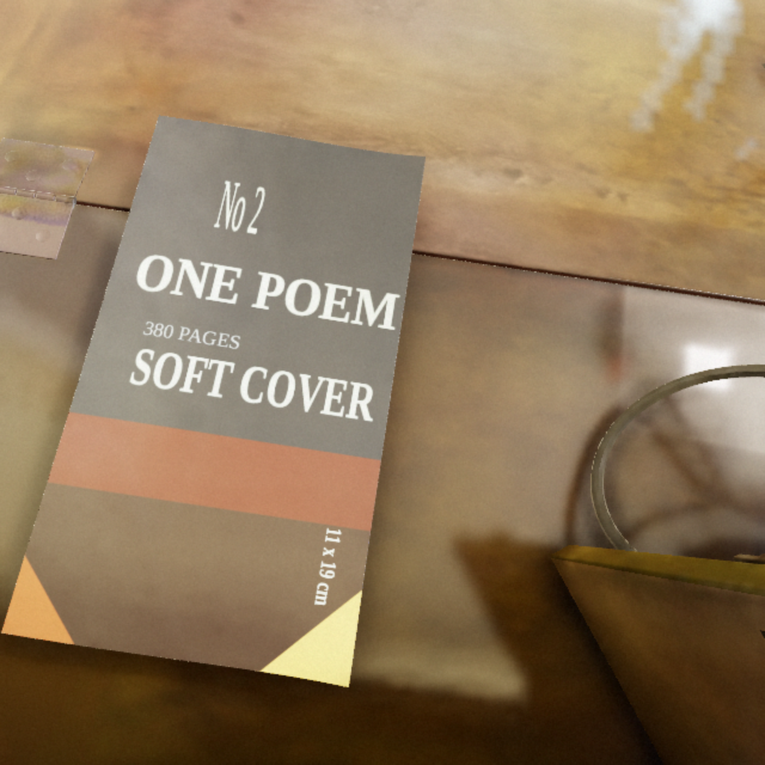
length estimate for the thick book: 0.191 meters
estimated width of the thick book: 0.108 meters
